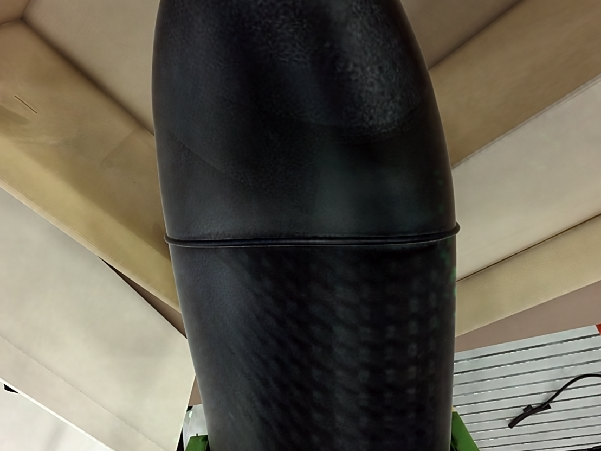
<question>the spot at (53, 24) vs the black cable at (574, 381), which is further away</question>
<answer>the black cable at (574, 381)</answer>
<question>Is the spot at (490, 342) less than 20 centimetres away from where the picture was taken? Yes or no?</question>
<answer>no</answer>
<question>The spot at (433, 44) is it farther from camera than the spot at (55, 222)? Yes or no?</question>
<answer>yes</answer>
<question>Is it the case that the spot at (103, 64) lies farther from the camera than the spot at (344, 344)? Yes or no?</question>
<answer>yes</answer>
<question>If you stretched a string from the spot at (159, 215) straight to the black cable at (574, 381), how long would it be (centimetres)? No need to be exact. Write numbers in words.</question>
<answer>sixty-five centimetres</answer>
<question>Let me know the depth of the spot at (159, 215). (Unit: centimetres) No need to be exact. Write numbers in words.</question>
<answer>twenty-seven centimetres</answer>
